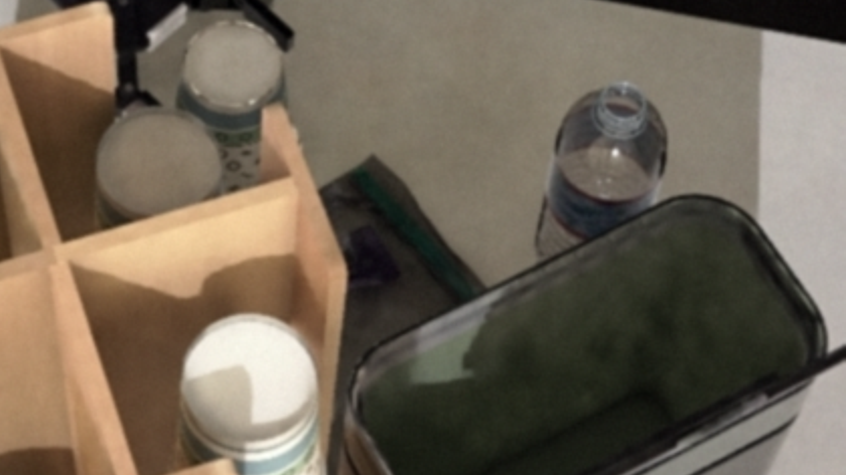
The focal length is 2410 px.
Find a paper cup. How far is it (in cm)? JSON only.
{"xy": [220, 391], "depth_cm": 99.8}
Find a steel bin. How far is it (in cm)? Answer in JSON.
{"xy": [585, 413], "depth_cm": 143.7}
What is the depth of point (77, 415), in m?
1.066
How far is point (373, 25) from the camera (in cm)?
160.0
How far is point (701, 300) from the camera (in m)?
1.350
